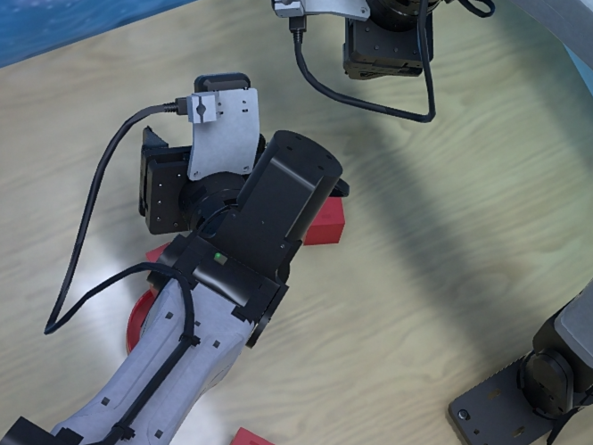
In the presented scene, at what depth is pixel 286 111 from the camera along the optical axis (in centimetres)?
109.8

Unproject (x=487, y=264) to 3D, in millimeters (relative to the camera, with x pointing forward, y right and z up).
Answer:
(1084, 188, -41)

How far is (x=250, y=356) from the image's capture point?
1.011 m

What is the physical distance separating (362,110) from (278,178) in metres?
0.378

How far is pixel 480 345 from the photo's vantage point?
3.463ft

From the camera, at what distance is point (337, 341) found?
40.58 inches

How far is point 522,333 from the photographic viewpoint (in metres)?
1.067

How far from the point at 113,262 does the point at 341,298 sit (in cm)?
21.6

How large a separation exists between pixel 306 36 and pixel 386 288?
0.275 meters

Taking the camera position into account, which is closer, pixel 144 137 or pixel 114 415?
pixel 114 415

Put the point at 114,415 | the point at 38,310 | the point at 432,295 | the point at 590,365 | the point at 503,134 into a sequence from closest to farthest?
the point at 114,415
the point at 590,365
the point at 38,310
the point at 432,295
the point at 503,134

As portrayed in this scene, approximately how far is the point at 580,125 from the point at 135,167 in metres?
0.467

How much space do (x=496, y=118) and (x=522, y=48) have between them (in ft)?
0.299

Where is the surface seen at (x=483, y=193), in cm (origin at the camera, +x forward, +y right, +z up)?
(110.9, 18.8, 2.9)

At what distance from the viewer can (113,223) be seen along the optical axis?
102.8 centimetres

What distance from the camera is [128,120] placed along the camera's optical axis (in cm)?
83.3

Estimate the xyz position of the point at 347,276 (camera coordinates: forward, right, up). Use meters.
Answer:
(1.053, 0.048, -0.052)

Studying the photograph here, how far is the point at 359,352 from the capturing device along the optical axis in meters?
1.031

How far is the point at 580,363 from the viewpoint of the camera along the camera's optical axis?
90.2 centimetres

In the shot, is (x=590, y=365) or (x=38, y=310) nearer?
(x=590, y=365)

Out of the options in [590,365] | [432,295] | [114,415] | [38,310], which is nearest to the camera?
[114,415]

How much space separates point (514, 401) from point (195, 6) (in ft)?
1.639

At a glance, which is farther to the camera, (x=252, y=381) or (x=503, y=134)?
(x=503, y=134)
